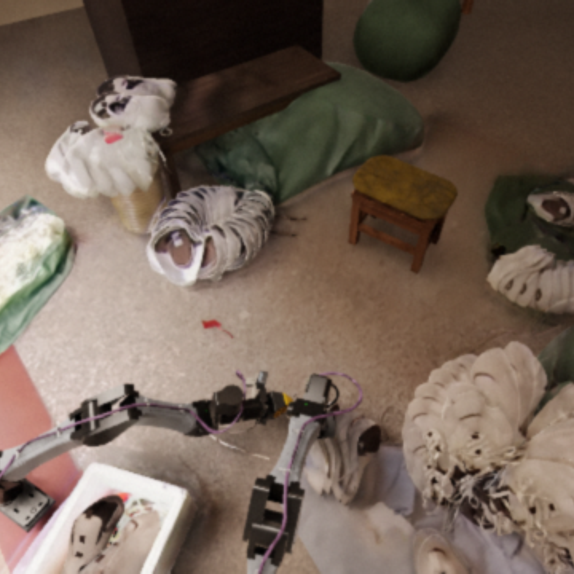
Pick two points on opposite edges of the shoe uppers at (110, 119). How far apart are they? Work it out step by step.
Real size ≈ 39.4 cm
Endpoints: (106, 195), (113, 76)
Apparent size = √((113 − 106)² + (195 − 76)²) = 119 px
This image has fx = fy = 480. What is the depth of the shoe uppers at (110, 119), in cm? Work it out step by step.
Distance from the camera = focal length × real size / apparent size = 480 × 39.4 / 119 = 158.9 cm
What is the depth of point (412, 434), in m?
1.288
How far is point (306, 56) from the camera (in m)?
2.158
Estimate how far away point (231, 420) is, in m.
1.261
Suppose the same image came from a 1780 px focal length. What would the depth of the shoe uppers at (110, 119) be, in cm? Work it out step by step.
Distance from the camera = focal length × real size / apparent size = 1780 × 39.4 / 119 = 589.3 cm
